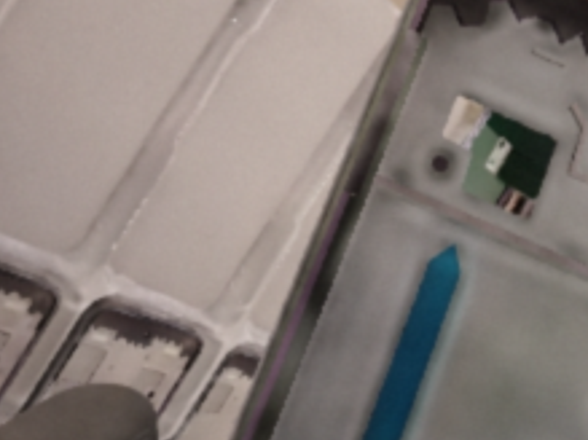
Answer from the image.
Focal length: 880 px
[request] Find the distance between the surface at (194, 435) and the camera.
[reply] 45.4cm
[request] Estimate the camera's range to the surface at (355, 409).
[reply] 12.4cm
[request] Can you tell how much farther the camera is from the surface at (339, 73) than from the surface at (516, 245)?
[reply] 28.7cm
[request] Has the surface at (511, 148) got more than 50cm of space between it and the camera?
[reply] Yes
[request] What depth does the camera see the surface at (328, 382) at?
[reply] 12.4cm
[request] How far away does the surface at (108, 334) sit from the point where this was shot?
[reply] 37.6cm
